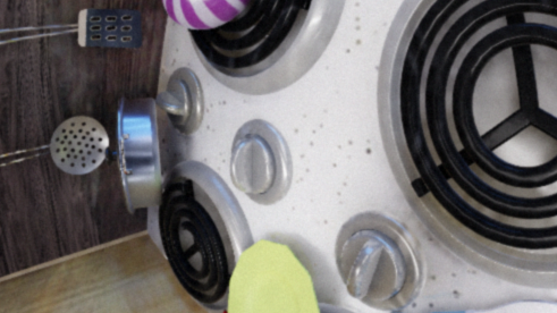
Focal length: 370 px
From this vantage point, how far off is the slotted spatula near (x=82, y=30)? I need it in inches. About 8.8 in.
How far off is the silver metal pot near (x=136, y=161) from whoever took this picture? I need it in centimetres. Estimated at 24.8 cm.
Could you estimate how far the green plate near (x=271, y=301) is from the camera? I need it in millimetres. It's roughly 240 mm from the lens.
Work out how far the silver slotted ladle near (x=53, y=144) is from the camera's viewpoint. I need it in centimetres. About 26.1 cm.
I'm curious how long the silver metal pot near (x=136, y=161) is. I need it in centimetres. My estimate is 8.4 cm.
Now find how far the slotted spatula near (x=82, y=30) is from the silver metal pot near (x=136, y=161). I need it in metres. 0.106 m
